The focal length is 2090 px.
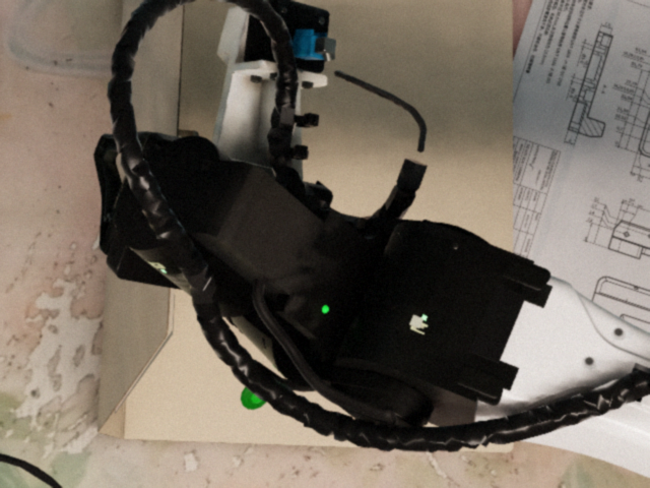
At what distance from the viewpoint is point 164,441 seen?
1.26m

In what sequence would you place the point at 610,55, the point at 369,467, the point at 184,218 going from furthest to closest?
the point at 610,55 → the point at 369,467 → the point at 184,218

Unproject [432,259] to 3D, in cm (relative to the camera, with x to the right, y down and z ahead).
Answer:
(4.4, 0.7, 86.6)

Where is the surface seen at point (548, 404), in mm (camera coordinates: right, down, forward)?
(91, 65, 845)

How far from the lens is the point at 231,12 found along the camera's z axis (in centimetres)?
100.3

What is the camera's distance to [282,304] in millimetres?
871

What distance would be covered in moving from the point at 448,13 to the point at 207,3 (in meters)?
0.16

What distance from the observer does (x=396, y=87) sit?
134.0 centimetres

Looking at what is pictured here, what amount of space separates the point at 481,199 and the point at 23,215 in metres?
0.29

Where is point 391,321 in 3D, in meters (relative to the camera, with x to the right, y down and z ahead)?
(0.027, 0.032, 0.858)

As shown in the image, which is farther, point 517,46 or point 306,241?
point 517,46

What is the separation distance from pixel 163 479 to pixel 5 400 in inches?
4.23

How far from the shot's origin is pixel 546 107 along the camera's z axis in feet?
4.41

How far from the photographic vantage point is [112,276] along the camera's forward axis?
1.25 metres

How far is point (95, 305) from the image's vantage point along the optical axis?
4.223 feet

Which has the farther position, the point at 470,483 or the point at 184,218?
the point at 470,483

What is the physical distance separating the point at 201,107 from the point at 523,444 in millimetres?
294

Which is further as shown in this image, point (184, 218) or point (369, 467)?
point (369, 467)

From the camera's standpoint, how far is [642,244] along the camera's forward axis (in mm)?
1318

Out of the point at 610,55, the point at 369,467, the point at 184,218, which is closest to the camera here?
the point at 184,218

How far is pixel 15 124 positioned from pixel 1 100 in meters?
0.02

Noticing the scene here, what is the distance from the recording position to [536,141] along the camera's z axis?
1.33 metres

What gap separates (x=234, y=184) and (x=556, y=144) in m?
0.52
